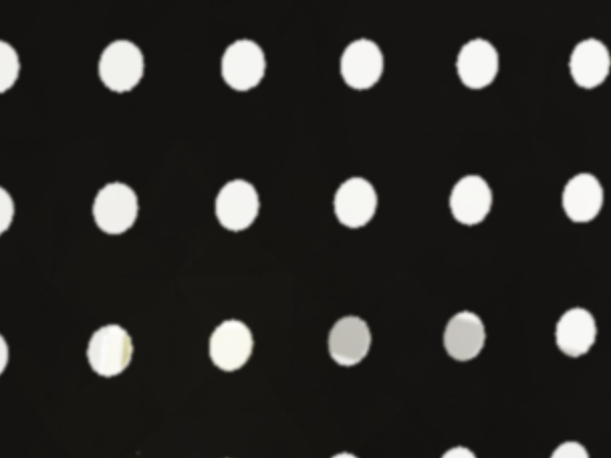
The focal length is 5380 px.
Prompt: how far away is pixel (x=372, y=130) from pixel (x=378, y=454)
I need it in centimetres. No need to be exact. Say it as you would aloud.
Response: Four centimetres

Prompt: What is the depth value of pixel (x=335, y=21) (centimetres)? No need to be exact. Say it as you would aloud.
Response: Sixty-one centimetres

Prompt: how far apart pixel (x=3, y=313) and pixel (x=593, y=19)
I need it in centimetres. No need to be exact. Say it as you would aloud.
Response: Eight centimetres

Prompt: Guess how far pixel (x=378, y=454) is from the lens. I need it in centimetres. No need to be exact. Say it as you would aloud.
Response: Sixty-two centimetres

